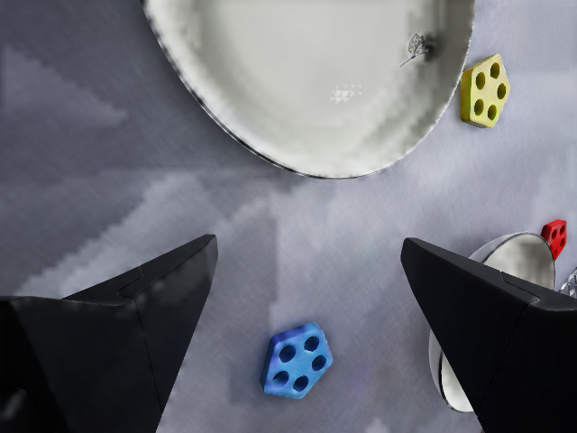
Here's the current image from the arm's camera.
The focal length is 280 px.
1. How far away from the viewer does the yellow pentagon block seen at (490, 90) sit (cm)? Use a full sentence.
From the viewpoint of this photo, the yellow pentagon block seen at (490, 90) is 21.5 centimetres away.
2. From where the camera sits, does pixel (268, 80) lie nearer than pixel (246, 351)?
Yes.
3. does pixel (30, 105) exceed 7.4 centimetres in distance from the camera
Yes.
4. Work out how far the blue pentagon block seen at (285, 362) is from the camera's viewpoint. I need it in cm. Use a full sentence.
The camera sees the blue pentagon block seen at (285, 362) at a depth of 17.9 centimetres.
